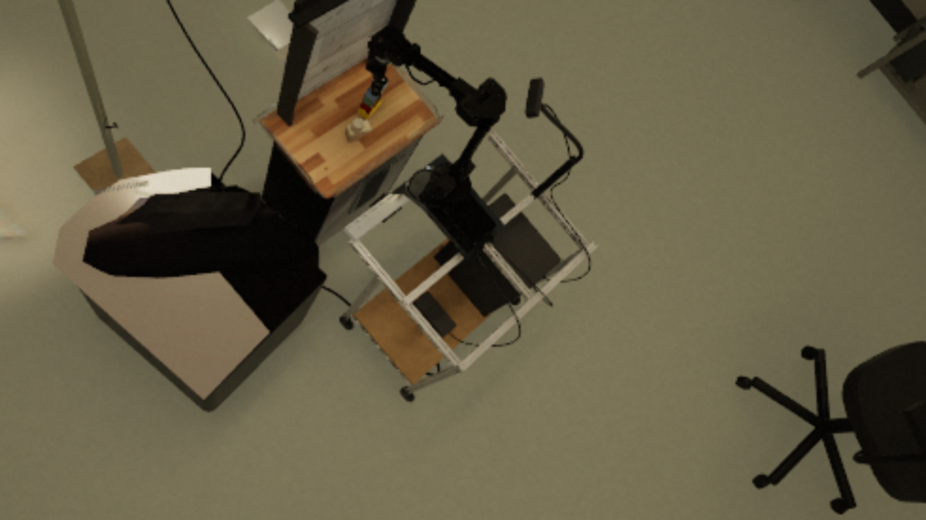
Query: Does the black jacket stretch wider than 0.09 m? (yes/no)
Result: yes
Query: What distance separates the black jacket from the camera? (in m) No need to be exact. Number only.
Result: 1.5
